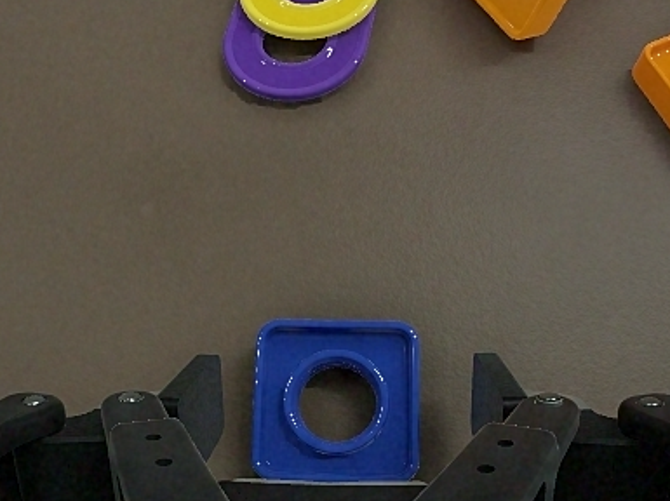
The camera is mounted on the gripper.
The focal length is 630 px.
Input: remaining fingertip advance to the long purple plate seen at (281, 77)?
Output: 5.2 centimeters
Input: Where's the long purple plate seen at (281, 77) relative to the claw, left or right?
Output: left
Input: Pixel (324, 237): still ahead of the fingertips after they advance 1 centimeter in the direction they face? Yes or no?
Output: yes
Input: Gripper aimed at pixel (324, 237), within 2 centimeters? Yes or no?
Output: no
